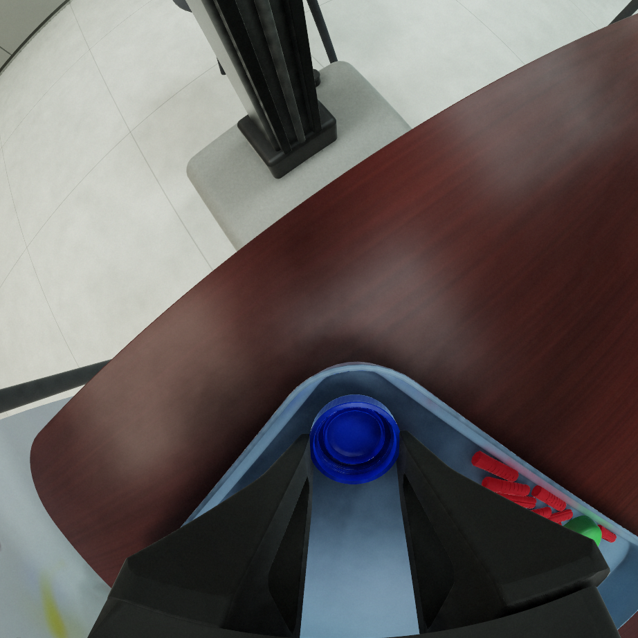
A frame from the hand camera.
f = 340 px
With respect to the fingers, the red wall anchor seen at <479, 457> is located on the right.
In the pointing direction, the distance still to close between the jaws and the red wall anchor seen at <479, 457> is 0.011 m.
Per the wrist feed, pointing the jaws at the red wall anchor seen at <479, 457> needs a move down.
